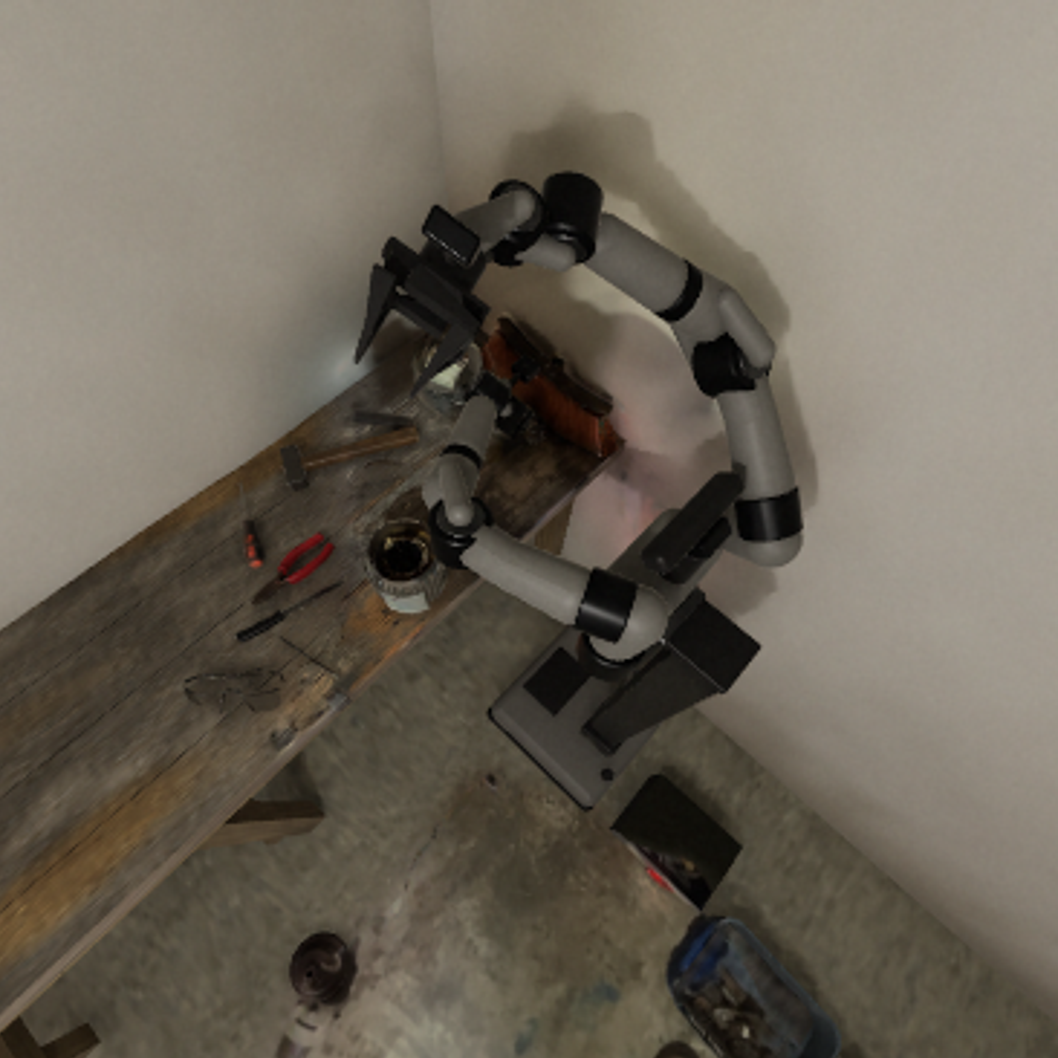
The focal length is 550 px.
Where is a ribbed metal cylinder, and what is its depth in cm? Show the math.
Position in the image: (417, 539)
Opposite edges: (384, 523), (422, 609)
Apparent size = √((422 − 384)² + (609 − 523)²) = 94 px
Physical size ≈ 17.4 cm
Distance from the camera = focal length × physical size ÷ apparent size = 550 × 17.4 ÷ 94 = 101.8 cm
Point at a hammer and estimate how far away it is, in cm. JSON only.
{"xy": [296, 463], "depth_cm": 115.0}
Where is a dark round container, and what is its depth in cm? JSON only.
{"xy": [319, 978], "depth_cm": 163.7}
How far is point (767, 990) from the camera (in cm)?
170.8
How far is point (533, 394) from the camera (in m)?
1.217
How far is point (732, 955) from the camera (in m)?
1.743
